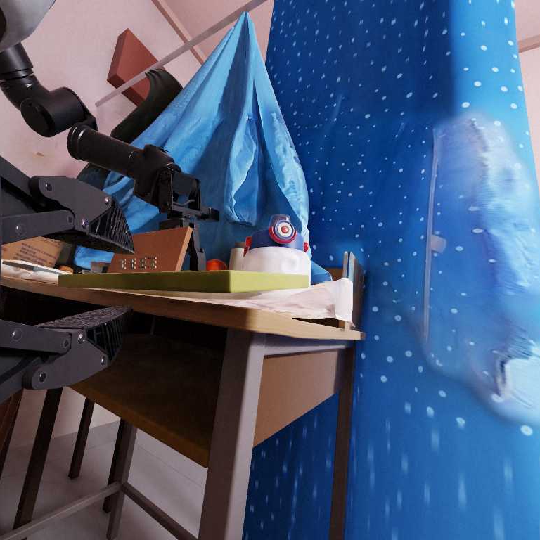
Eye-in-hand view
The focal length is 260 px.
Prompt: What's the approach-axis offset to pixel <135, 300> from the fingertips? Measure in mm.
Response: 38mm more.

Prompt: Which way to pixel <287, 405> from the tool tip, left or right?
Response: Right.

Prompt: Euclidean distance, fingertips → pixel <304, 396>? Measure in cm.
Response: Looks like 28.0cm.

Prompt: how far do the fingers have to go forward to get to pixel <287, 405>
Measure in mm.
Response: I'd say 122mm.

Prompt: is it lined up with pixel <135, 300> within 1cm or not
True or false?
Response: False.

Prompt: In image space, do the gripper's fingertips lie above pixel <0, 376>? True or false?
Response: True.

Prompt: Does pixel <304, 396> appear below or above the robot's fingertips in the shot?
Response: Pixel <304, 396> appears below the robot's fingertips in the shot.

